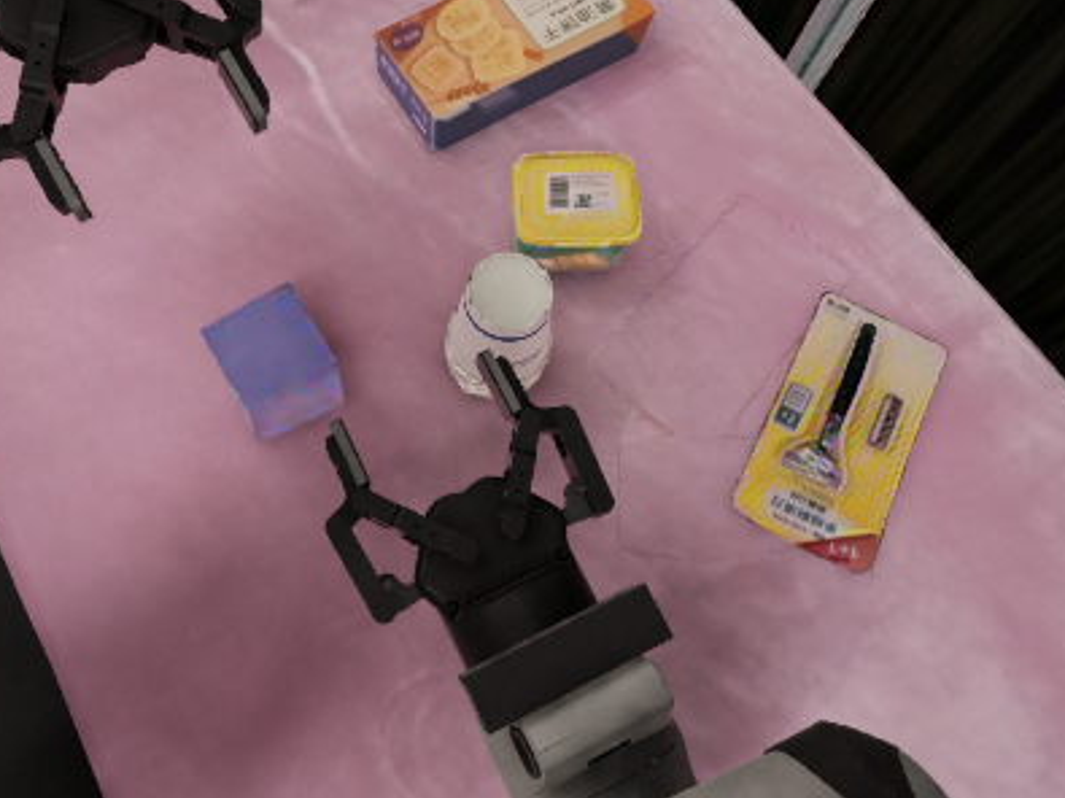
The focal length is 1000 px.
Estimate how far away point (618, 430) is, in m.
0.710
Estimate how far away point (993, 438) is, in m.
0.704
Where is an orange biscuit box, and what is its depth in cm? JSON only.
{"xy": [478, 71], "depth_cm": 76.5}
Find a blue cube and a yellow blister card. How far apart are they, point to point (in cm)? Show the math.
Blue cube: at (306, 373), depth ≈ 64.9 cm
Yellow blister card: at (856, 413), depth ≈ 70.8 cm
Offset in the image plane ≈ 38.5 cm
Depth offset = 70.8 - 64.9 = 5.9 cm
Straight-line distance = sqrt(offset in the image plane^2 + depth offset^2) = sqrt(38.5^2 + 5.9^2) = 38.9 cm
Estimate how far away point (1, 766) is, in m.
1.144
